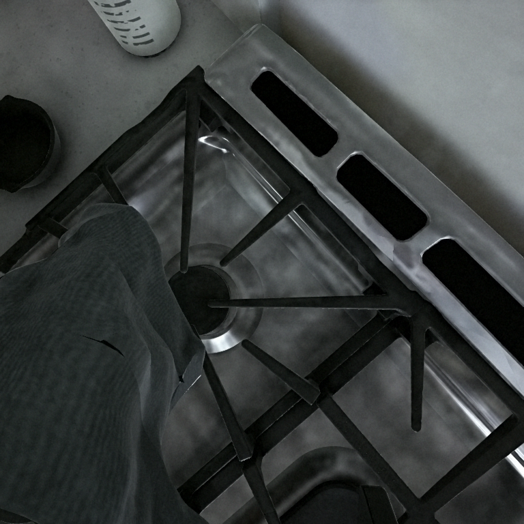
How far to the side of the end effector does pixel [181, 237] lie? Answer: 6.2 cm to the left
How far to the side of the end effector does pixel [160, 201] lie? Answer: 10.2 cm to the left
How far to the side of the end effector does pixel [523, 468] lie? Answer: 24.0 cm to the right
What's the approach-axis offset to pixel [160, 201] from the fingertips? Answer: roughly 27.8 cm
up or down in the picture so the gripper points at pixel [160, 201] Answer: up
